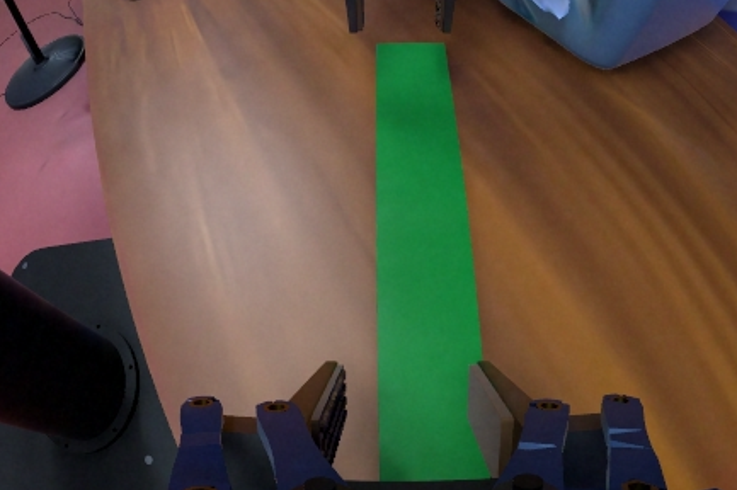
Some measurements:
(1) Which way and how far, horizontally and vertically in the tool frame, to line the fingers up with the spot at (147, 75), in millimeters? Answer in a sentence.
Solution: It's 202mm left and 190mm up.
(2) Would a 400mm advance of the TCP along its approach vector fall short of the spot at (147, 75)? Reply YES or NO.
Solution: NO
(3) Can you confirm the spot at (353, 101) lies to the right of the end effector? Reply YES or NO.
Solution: NO
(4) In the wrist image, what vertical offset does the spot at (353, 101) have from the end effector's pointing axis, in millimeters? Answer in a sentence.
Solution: Nudge it 146mm up.
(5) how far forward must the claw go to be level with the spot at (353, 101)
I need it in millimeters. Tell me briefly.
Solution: About 141mm along the axis.
